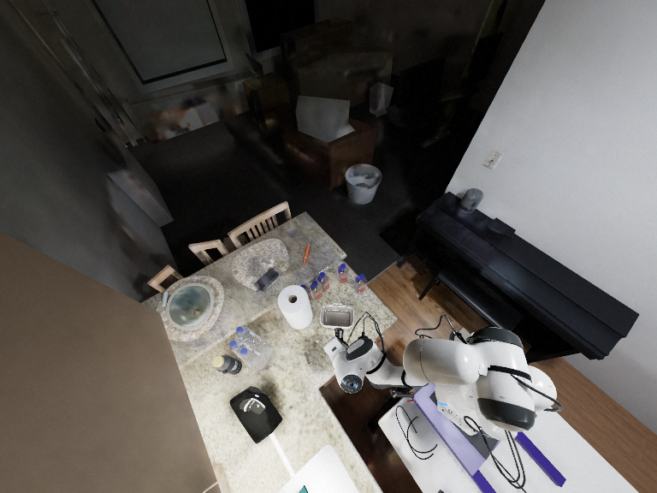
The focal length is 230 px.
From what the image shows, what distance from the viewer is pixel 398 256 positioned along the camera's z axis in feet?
8.559

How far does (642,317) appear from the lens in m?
1.416

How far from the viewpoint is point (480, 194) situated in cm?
176.9

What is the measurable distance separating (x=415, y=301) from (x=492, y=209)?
106.6cm

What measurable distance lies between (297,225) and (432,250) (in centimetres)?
164.5

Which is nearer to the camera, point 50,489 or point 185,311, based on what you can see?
point 50,489

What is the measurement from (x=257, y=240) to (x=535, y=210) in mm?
1906

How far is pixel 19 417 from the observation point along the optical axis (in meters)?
0.288

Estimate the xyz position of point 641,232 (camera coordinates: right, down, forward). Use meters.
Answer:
(1.673, -0.076, 1.234)

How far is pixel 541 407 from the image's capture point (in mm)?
542

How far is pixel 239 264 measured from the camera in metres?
1.424

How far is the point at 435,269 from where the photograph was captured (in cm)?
251.0

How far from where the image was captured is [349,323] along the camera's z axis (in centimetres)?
131.3

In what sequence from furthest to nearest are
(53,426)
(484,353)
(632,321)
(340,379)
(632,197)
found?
(632,321) → (632,197) → (340,379) → (484,353) → (53,426)

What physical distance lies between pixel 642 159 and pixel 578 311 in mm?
899

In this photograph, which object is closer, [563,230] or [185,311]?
[185,311]

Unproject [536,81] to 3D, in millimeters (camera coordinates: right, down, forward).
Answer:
(1137, -899, 1259)
